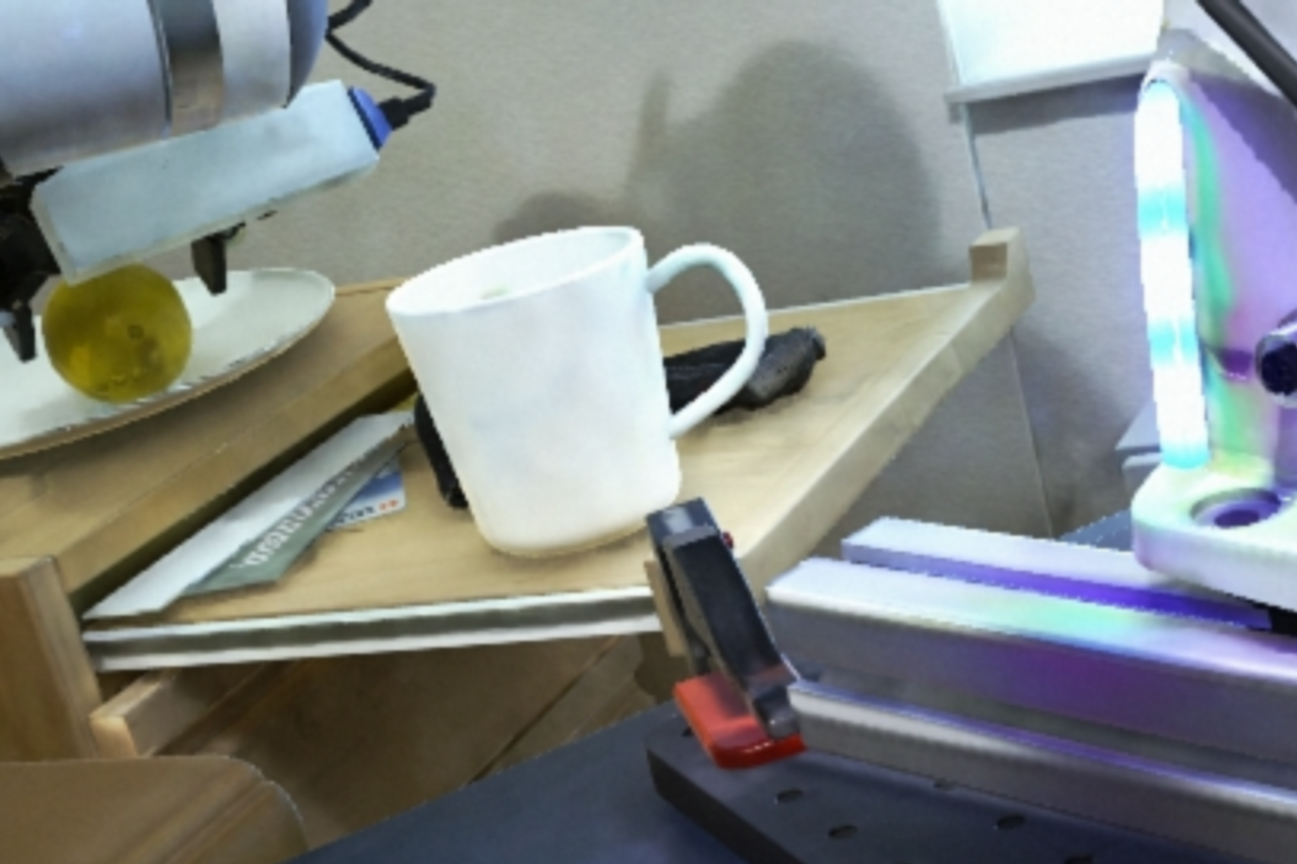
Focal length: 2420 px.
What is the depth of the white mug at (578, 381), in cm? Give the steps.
Real size ≈ 12.7 cm
Endpoints: (440, 439), (764, 303)
Size in the image = √((764 − 440)² + (439 − 303)²) = 351 px
Distance = focal length × real size / size in the image = 2420 × 12.7 / 351 = 87.6 cm
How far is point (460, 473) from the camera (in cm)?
89.0
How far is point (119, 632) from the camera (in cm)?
94.3
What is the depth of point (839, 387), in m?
1.010
